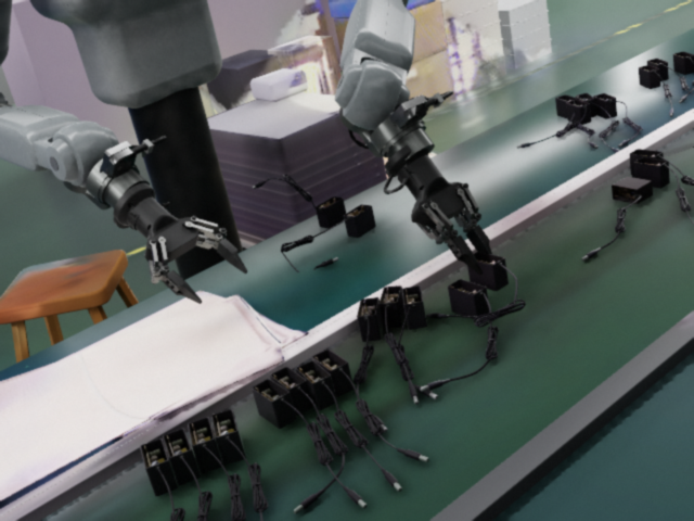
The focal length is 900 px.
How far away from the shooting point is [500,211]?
151.3cm

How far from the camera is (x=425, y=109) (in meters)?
1.213

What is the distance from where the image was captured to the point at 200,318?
4.426ft

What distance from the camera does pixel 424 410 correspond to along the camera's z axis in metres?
1.031

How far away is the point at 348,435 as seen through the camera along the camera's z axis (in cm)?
101.6

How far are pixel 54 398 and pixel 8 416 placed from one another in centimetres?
6.3

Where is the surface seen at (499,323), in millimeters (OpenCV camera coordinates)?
(200, 83, 1175)

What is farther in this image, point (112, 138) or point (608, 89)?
point (608, 89)

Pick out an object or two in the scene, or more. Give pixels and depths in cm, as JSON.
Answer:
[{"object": "orange stool", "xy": [46, 289], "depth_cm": 241.5}, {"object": "black plug housing", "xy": [655, 168], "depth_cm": 145.3}, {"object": "adapter", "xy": [317, 378], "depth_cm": 106.7}]

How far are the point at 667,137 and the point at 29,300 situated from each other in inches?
64.35

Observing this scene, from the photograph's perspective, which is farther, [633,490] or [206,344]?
[206,344]

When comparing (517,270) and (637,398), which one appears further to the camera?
(517,270)

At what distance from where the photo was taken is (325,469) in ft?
3.179

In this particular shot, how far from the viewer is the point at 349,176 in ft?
7.050

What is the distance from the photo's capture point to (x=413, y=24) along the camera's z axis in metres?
1.374

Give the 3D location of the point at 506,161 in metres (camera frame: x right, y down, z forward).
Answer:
(0.308, -0.191, 1.727)

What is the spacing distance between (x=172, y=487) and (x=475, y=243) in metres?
0.520

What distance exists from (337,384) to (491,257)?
0.291 metres
